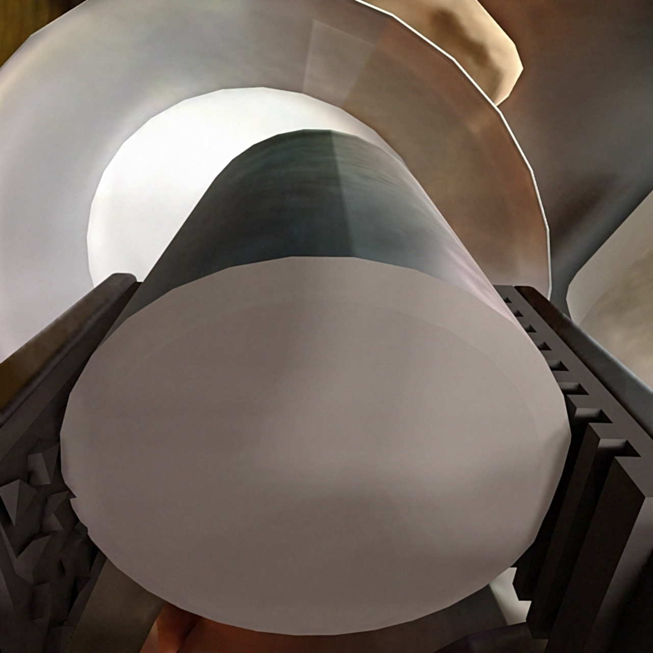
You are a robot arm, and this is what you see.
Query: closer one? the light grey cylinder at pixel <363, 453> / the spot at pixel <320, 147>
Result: The light grey cylinder at pixel <363, 453> is nearer the lens.
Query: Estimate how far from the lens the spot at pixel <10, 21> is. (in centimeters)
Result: Its depth is about 13.5 cm.
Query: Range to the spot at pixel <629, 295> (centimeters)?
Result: It's about 15.3 cm away.
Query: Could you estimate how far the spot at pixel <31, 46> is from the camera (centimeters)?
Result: The spot at pixel <31, 46> sits about 10.2 cm away.
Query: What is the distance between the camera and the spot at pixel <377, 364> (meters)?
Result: It's about 0.038 m away.
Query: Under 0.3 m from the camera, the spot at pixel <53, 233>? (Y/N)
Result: Y
